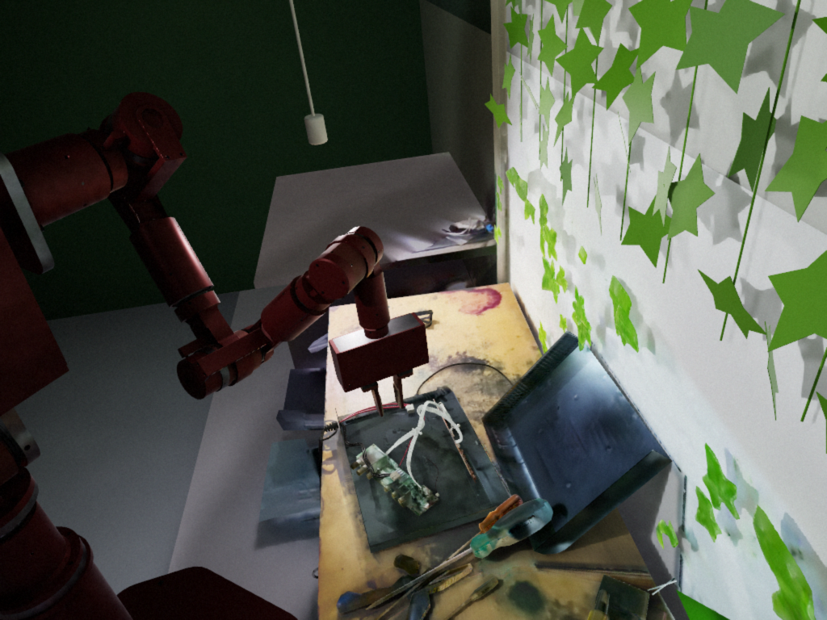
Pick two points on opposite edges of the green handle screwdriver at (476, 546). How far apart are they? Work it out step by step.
Physical size ≈ 26.8 cm
Edges: (370, 608), (550, 505)
Size in the image = √((550 - 370)² + (608 - 505)²) = 207 px
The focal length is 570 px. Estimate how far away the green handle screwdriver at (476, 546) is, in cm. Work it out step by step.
Distance from the camera = focal length · physical size / size in the image = 570 · 26.8 / 207 = 73.8 cm
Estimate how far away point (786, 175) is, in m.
0.400
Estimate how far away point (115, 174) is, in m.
0.777
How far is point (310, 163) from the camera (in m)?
2.680
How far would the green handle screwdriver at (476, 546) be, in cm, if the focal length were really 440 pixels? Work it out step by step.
Distance from the camera = focal length · physical size / size in the image = 440 · 26.8 / 207 = 57.0 cm
